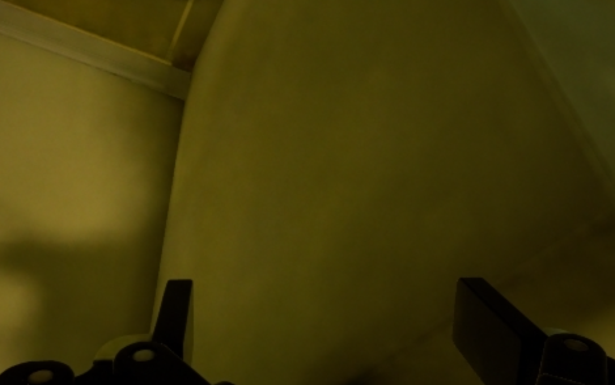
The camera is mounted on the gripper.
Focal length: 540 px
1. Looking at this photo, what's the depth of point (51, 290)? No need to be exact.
about 70 cm
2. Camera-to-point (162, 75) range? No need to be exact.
about 105 cm
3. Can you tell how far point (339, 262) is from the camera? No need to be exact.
about 32 cm
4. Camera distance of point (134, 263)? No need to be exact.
about 79 cm
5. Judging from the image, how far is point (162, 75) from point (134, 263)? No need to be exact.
about 43 cm
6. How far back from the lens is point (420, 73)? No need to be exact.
about 30 cm
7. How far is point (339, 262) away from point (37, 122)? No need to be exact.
about 71 cm
